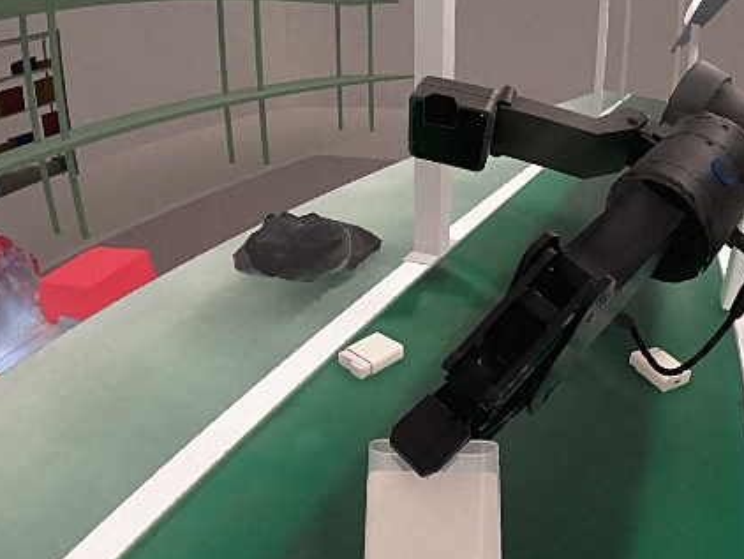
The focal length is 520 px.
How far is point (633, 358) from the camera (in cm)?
48.6
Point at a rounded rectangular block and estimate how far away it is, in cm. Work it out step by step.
Location: (401, 505)
Edges: (366, 509), (500, 509)
Size in pixels = 500 - 366 = 134 px
True size ≈ 4.0 cm
Depth = focal length × true size / size in pixels = 520 × 4.0 / 134 = 15.5 cm
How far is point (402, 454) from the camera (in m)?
0.149
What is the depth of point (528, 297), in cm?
14.6
